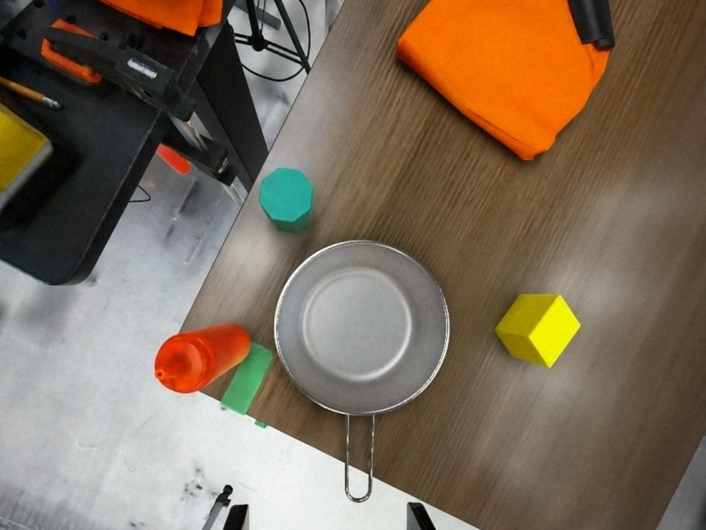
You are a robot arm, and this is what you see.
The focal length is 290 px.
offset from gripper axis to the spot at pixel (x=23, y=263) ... Left by 22.5 centimeters, up by 11.9 centimeters.
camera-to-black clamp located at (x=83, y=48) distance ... 18.1 centimeters.
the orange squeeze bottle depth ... 15.8 centimeters.
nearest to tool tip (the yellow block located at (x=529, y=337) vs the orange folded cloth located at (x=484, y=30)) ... The yellow block.
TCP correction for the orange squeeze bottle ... Left by 6.8 centimeters, up by 6.5 centimeters.
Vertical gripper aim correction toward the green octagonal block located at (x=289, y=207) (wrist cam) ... Up.
